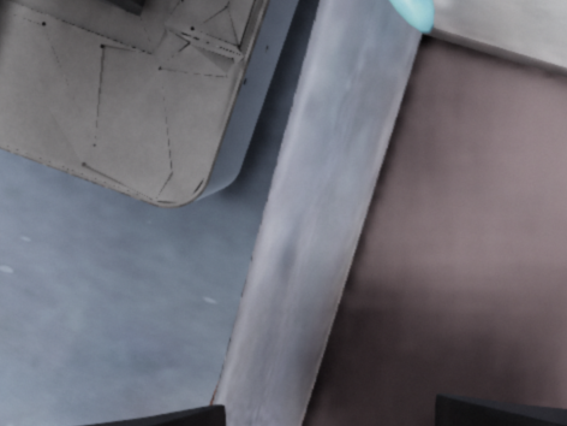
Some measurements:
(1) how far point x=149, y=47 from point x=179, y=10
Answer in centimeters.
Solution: 5.2 cm
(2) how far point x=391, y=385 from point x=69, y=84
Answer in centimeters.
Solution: 60.0 cm
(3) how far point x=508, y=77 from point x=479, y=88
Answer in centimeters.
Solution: 0.9 cm
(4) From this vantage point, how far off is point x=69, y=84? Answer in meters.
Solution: 0.687 m
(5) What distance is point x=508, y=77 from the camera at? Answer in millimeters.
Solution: 167 mm
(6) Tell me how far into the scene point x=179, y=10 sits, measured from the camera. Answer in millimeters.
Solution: 662 mm
